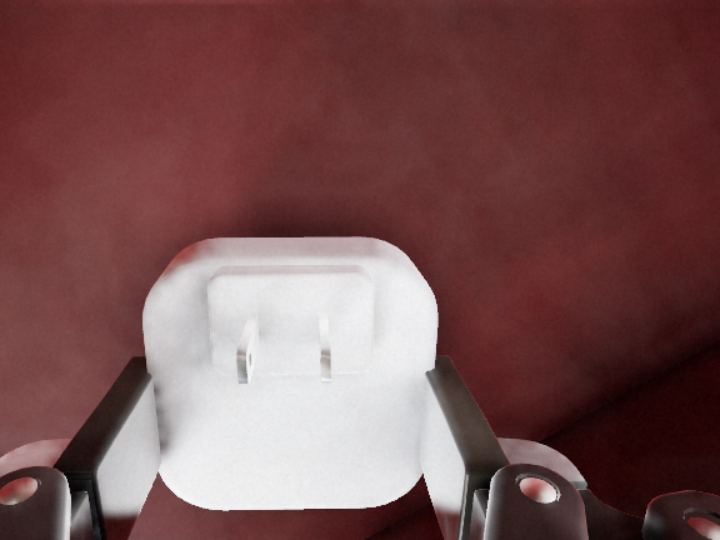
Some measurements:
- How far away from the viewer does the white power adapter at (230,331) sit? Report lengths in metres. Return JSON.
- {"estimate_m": 0.091}
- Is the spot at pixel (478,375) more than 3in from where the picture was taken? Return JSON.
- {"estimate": true}
